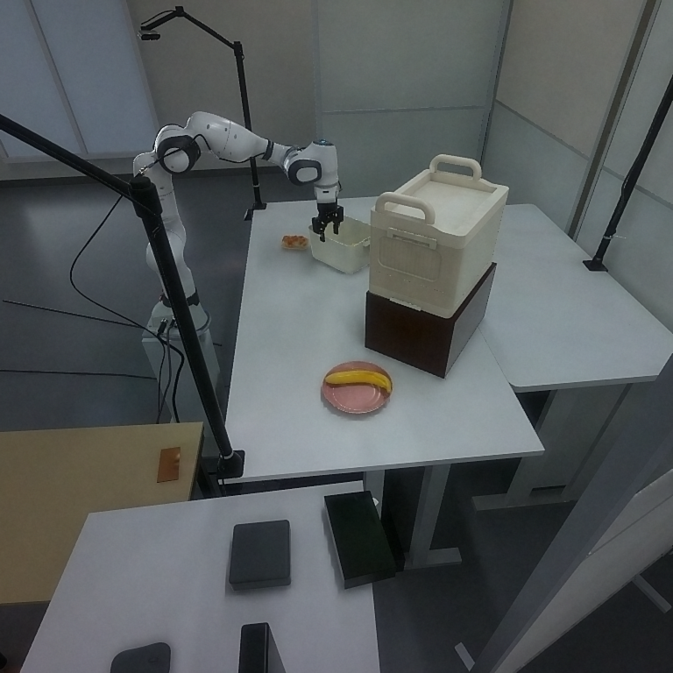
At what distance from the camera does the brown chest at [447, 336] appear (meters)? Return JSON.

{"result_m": 1.18}

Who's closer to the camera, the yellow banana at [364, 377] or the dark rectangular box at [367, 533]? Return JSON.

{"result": "dark rectangular box"}

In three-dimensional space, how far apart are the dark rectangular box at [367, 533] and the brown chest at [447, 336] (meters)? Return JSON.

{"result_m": 0.54}

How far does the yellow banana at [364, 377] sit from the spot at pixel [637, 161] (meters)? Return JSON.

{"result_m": 1.18}

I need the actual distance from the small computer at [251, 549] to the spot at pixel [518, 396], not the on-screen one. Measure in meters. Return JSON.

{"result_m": 1.72}

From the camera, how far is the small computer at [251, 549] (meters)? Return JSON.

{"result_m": 0.90}

